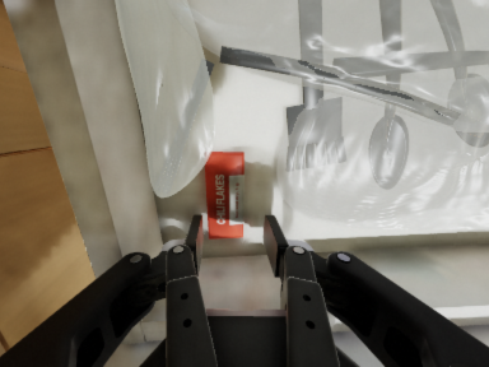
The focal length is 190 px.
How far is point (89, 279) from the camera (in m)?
0.267
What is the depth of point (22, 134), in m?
0.187
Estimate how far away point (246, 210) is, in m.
0.147
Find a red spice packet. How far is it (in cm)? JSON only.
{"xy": [227, 226], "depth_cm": 14.6}
